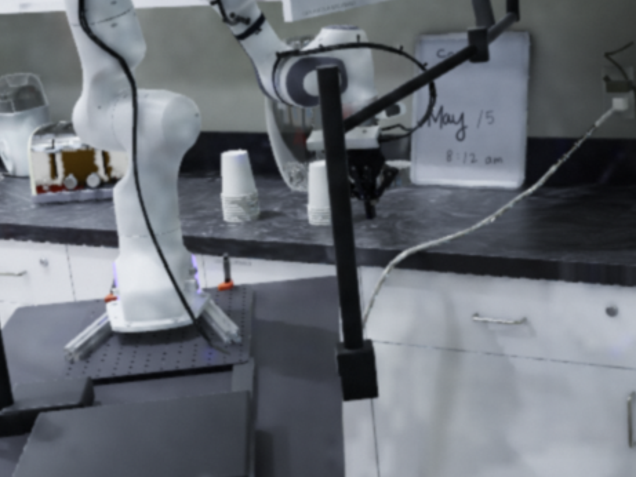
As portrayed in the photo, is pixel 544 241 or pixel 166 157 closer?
pixel 166 157

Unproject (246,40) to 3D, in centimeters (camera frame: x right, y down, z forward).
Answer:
(-12.6, -34.9, 238.8)

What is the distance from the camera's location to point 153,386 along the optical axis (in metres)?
2.119

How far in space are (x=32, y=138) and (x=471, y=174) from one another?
3.564 feet

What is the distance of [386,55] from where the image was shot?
323.1cm

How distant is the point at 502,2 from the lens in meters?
3.034

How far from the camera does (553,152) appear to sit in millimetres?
3042

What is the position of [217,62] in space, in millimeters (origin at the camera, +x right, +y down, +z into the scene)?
(-260, -455, 3505)

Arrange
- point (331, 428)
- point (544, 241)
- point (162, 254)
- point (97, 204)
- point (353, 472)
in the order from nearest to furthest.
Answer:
1. point (331, 428)
2. point (162, 254)
3. point (544, 241)
4. point (353, 472)
5. point (97, 204)

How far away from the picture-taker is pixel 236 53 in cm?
346.4

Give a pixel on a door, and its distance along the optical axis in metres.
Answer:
(544, 462), 2.591 metres

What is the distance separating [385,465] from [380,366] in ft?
0.738

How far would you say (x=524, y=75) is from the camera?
3017mm

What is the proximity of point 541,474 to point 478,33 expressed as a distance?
917mm

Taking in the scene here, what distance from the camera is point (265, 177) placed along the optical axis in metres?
3.426

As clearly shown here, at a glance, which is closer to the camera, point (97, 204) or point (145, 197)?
point (145, 197)

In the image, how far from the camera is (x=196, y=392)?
6.809 ft

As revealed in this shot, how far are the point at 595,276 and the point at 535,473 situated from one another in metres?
0.444
